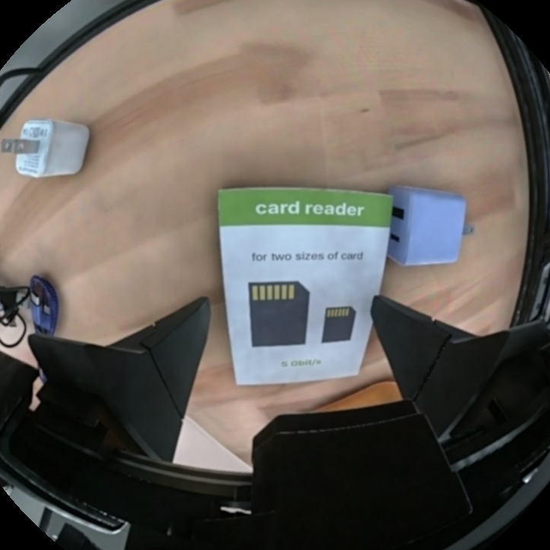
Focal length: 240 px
Prompt: Check if the small white block at (66, 144) is closer to camera than the blue bundled cord at (39, 315).
Response: Yep

Prompt: Find the depth of the white printed box at (310, 325). (Unit: centimetres)
Response: 12.2 centimetres

Prompt: Does the lavender block at (437, 224) fall at a range of less than 4 centimetres from the camera?
Response: Nope

Prompt: ok so pixel (469, 215) and pixel (385, 110), which one is further away from the camera in this shot
Response: Pixel (469, 215)

